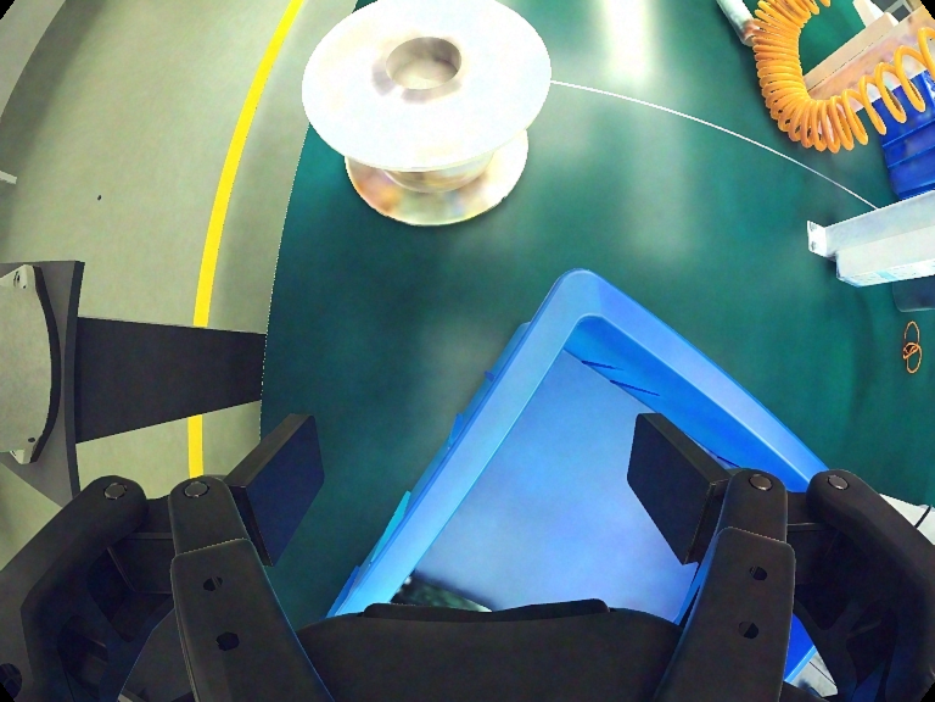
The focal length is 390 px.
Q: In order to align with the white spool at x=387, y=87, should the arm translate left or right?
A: left
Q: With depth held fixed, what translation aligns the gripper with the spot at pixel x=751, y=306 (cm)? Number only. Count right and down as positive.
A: (27.9, -1.5)
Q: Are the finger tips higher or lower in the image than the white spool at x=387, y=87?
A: Lower
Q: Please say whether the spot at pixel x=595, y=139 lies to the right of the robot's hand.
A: Yes
